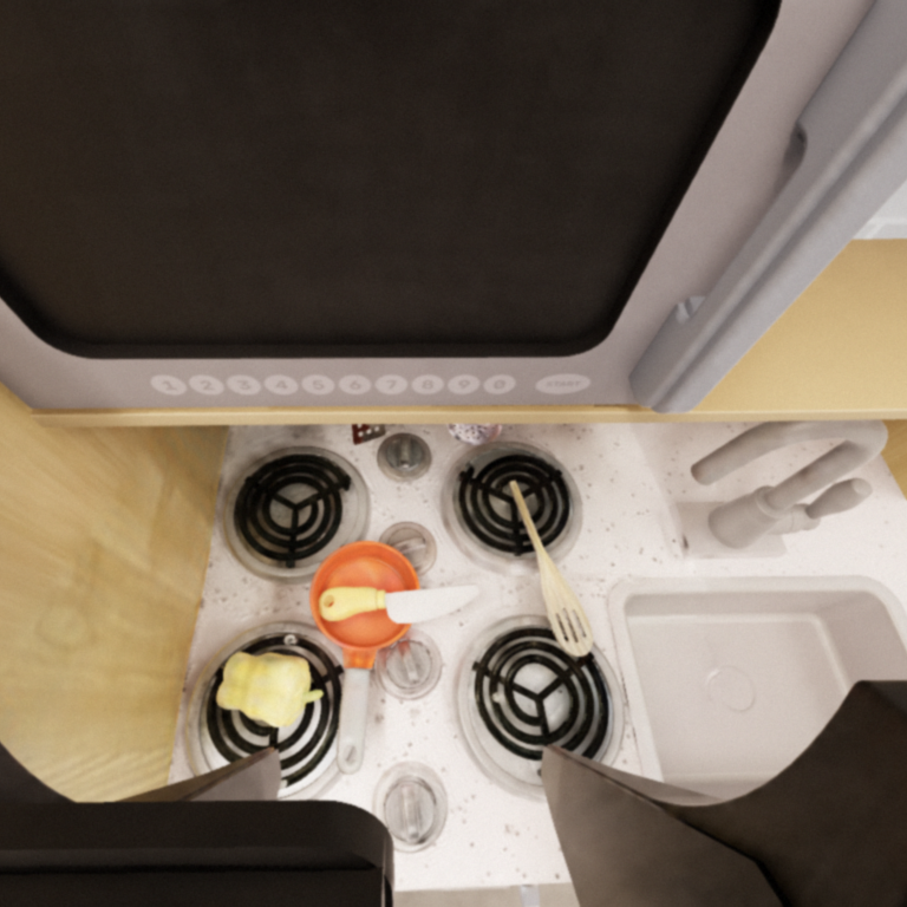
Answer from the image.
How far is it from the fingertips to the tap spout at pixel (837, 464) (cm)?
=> Approx. 35.8 centimeters.
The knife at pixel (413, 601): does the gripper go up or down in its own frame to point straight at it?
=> Down.
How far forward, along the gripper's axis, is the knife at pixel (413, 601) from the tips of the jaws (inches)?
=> Approx. 9.1 inches.
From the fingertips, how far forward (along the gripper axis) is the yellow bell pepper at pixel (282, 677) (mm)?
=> Approx. 164 millimeters.
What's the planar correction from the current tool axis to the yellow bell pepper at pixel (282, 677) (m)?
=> Left: 0.086 meters, down: 0.126 meters.
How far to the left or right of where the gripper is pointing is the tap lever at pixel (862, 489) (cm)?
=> Right: 34.8 centimeters.
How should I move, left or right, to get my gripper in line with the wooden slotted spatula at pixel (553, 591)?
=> Right.
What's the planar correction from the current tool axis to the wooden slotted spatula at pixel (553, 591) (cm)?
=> Right: 12.0 centimeters, down: 11.8 centimeters.
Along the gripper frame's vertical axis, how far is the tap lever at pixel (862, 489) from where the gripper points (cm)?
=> Down: 2.4 centimeters.
